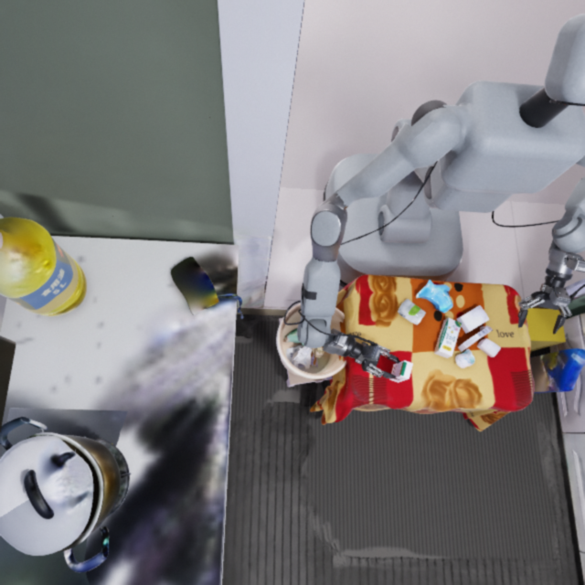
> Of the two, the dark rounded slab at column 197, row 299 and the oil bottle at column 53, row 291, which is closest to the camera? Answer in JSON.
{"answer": "oil bottle"}
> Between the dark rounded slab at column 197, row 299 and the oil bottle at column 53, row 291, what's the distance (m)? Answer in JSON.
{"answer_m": 0.35}
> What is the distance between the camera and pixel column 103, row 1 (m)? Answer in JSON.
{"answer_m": 0.61}
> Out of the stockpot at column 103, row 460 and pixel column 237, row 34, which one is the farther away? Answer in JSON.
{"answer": "stockpot at column 103, row 460"}
